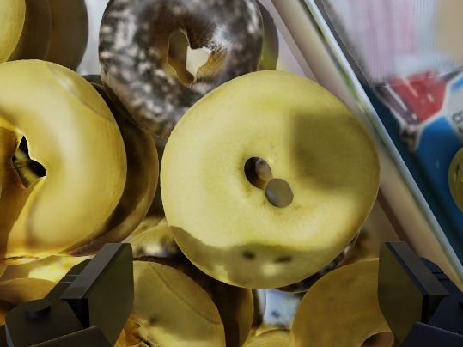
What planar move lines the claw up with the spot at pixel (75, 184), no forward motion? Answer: 6.4 cm to the left, 2.2 cm up
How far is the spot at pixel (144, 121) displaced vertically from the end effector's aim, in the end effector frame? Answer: 4.1 cm up
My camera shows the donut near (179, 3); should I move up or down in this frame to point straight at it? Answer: Up
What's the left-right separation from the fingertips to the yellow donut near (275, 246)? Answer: 0.7 cm to the right
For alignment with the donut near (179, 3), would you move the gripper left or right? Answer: Left
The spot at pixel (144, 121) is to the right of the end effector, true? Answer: No
